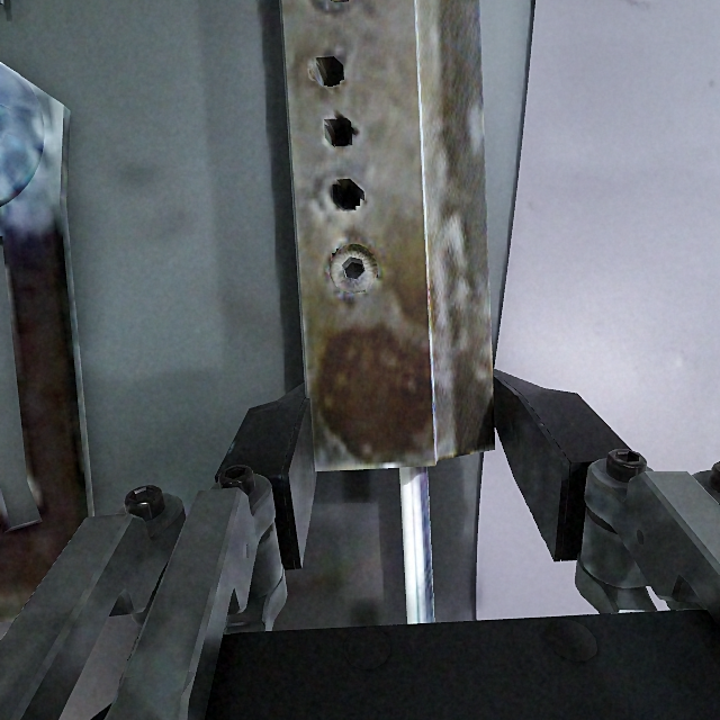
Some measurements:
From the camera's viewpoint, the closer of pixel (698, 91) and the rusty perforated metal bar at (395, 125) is the rusty perforated metal bar at (395, 125).
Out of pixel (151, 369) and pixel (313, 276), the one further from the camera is pixel (151, 369).
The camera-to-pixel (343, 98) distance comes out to 10.6 centimeters.
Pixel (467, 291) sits 11.7 centimeters from the camera.
